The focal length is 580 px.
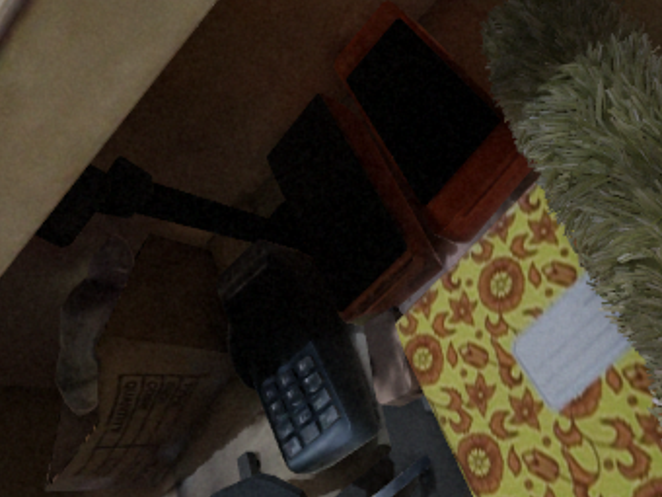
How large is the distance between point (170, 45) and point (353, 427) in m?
0.30

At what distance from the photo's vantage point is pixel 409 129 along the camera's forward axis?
408mm

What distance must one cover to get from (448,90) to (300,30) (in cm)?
16.9

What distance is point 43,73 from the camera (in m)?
0.17

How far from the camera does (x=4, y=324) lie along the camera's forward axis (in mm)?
705

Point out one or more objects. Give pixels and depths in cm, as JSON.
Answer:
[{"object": "orange rectangular box", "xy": [419, 100], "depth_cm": 40.7}, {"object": "black keypad machine", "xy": [310, 369], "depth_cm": 42.4}, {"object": "carton", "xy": [117, 373], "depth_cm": 51.5}]

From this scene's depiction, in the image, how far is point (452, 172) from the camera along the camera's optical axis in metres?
0.38

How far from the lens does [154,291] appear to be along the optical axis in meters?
0.56

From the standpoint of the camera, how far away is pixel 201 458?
576 mm

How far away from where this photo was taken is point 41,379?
805mm

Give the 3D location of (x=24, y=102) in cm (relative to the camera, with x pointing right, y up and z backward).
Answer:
(-8.2, 4.1, -17.3)

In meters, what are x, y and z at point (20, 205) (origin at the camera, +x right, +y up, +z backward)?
(-0.095, 0.015, -0.201)

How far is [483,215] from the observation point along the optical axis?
1.260 ft
